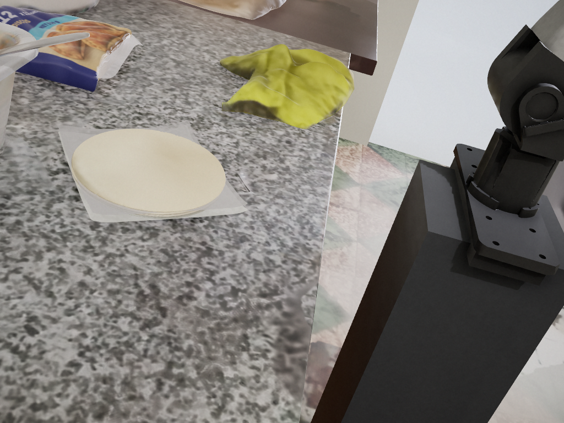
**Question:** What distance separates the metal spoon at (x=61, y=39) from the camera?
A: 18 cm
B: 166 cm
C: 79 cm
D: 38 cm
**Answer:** D

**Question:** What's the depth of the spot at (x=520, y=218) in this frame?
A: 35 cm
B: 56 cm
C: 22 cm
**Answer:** B

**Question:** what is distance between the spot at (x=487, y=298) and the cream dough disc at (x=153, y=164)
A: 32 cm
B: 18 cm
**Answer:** A

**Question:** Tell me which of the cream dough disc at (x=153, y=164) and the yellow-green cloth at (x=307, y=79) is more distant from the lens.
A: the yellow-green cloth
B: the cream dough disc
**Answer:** A

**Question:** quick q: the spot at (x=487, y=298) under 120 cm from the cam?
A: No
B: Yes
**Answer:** B

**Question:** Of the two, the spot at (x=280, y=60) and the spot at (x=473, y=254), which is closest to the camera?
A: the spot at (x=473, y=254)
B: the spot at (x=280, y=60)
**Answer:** A

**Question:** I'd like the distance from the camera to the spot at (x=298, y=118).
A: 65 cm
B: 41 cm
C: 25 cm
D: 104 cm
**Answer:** A

